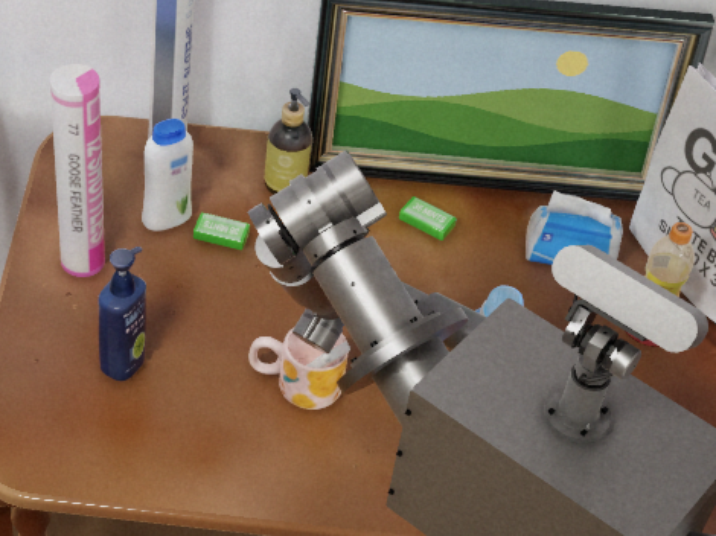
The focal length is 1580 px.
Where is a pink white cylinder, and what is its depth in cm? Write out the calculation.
Position in the image: (78, 203)
Edges: (56, 184), (102, 183)
Size in the image = √((102 - 56)² + (184 - 183)²) = 46 px
Real size ≈ 6.9 cm
Distance from the camera = focal length × real size / size in the image = 1580 × 6.9 / 46 = 237.0 cm
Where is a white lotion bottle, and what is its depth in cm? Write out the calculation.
Position in the image: (172, 185)
Edges: (145, 180), (190, 181)
Size in the image = √((190 - 145)² + (181 - 180)²) = 45 px
Real size ≈ 7.5 cm
Distance from the camera = focal length × real size / size in the image = 1580 × 7.5 / 45 = 263.3 cm
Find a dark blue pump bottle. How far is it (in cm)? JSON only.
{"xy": [118, 361], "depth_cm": 236.3}
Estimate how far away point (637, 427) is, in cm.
162.6
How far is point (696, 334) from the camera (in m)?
1.481
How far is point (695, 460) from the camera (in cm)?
160.0
